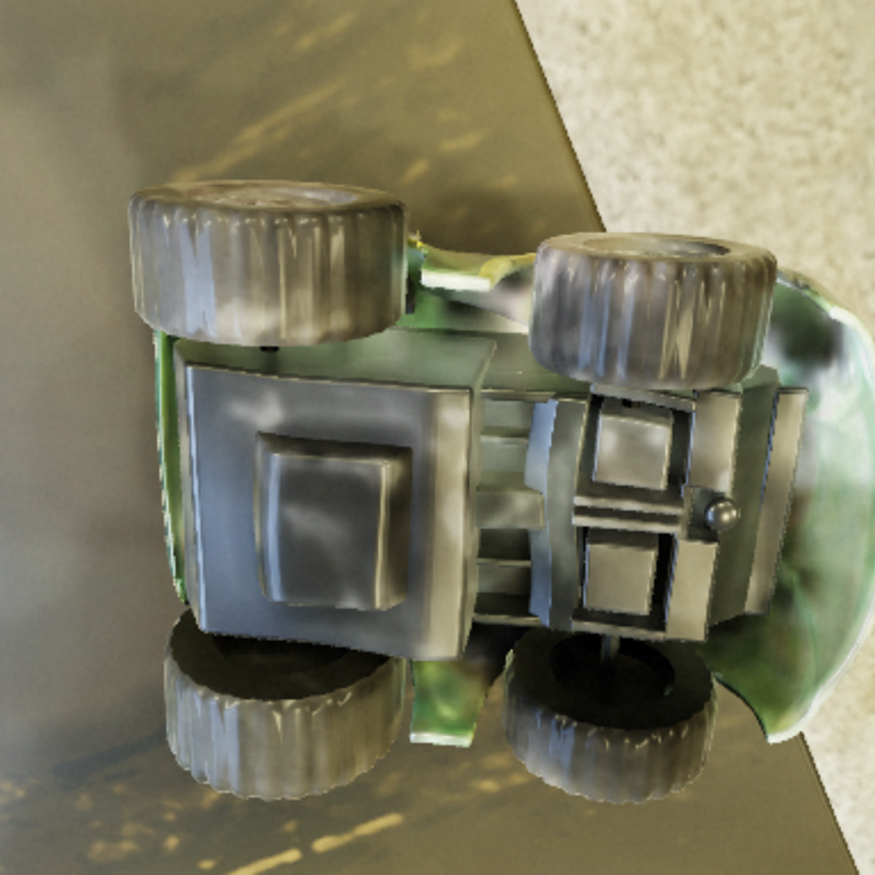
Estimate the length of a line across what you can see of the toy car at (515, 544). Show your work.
Physical span ≈ 5.6 cm
Opposite edges: (513, 754), (519, 255)
Apparent span = √((519 − 513)² + (754 − 255)²) = 499 px
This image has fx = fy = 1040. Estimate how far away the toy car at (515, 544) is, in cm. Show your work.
Distance = focal length × physical span / apparent span = 1040 × 5.6 / 499 = 11.7 cm
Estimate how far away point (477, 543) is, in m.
0.119
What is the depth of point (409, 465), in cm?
10.4
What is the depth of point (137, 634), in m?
0.164
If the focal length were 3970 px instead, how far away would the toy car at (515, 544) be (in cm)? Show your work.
Distance = focal length × physical span / apparent span = 3970 × 5.6 / 499 = 44.6 cm
